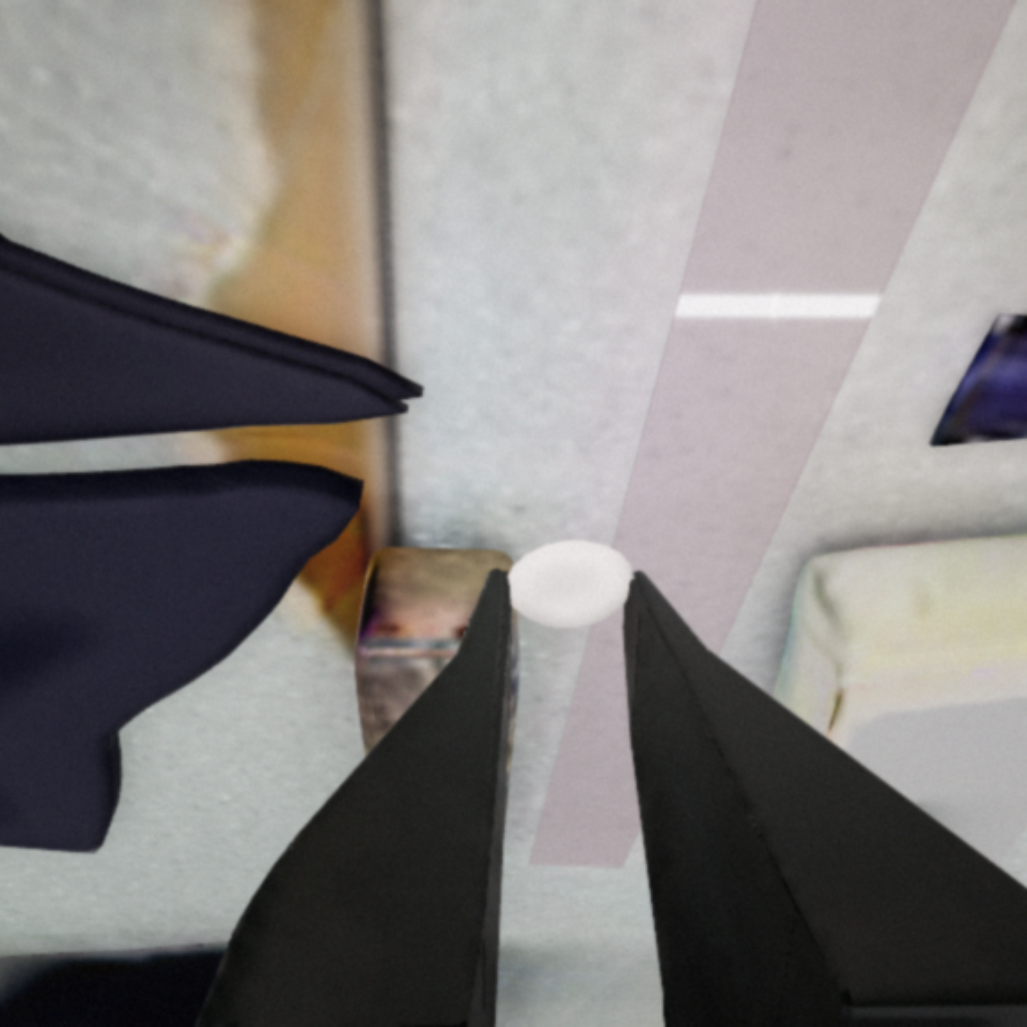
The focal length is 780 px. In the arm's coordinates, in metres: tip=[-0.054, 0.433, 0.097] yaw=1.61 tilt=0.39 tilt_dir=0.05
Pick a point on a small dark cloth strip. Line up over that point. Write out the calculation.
Small dark cloth strip: pixel (1001, 386)
Where the gripper would land: (538, 348)
Gap right in the image ≈ 0.125 m
Gap up in the image ≈ -0.011 m
Image right, in the arm's axes = (cos(yaw), sin(yaw)) = (cos(1.61), sin(1.61)) = (-0.039, 0.999)
Image up, in the arm's axes = (-sin(yaw), cos(yaw)) = (-0.999, -0.039)
Move = gap right × image right + gap up × image up = 0.125 × (-0.039, 0.999) + (-0.011) × (-0.999, -0.039) = (0.006, 0.125) m
Goal = tip + move = (-0.054, 0.433) + (0.006, 0.125) = (-0.048, 0.558) m
Distance to move = √(0.006² + 0.125²) = 0.125 m
Lined up already (within 0.02 m)? 0.125 ≥ 0.02, so no
